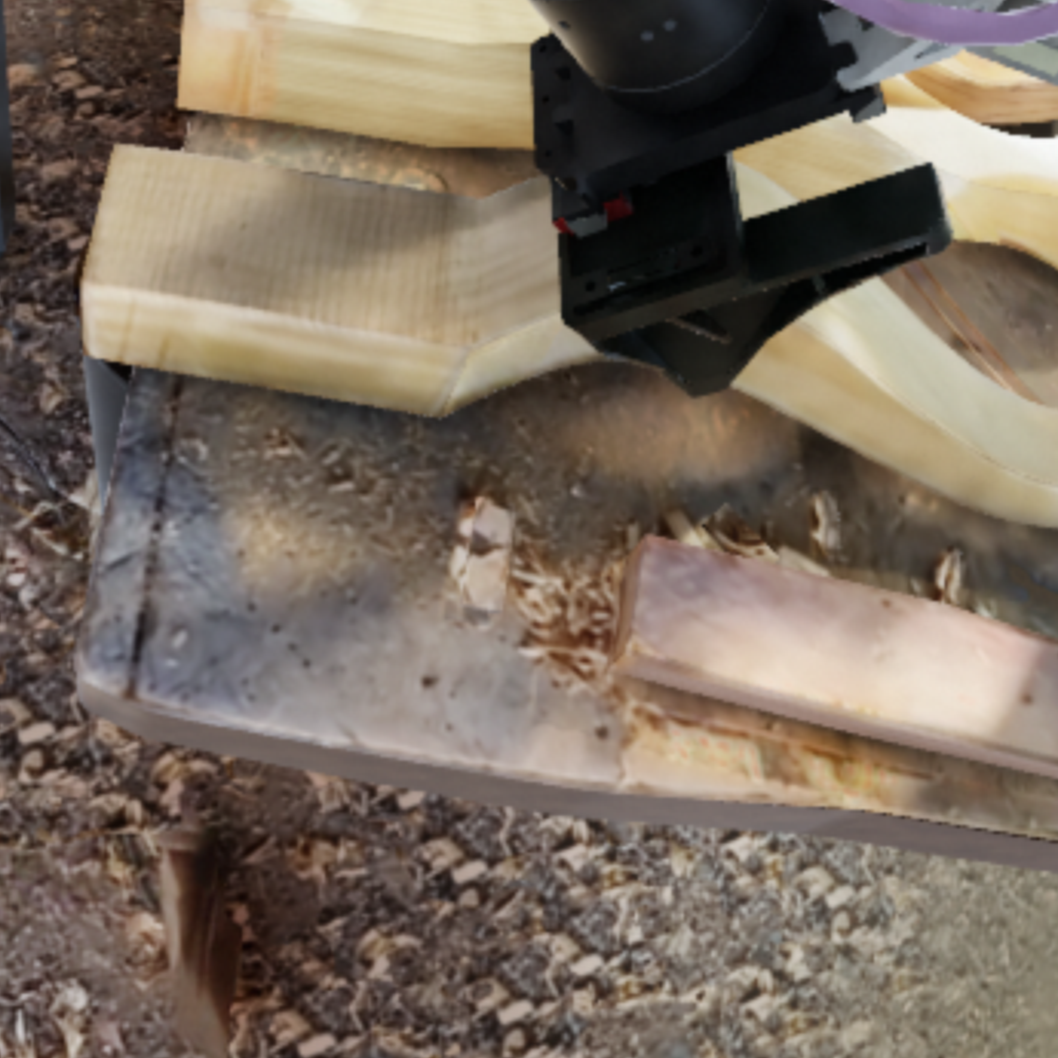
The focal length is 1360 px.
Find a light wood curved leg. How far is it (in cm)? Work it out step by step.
Position in the image: (259, 299)
Opposite edges: (344, 401), (361, 181)
Span in pixels = √((361 − 344)² + (401 − 181)²) = 221 px
Actual span ≈ 6.9 cm
Depth = focal length × actual span / span in pixels = 1360 × 6.9 / 221 = 42.5 cm
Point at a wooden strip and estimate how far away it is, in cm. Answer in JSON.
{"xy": [780, 614], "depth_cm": 40.7}
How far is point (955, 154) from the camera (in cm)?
47.0
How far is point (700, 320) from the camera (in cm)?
35.5
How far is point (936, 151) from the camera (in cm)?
46.6
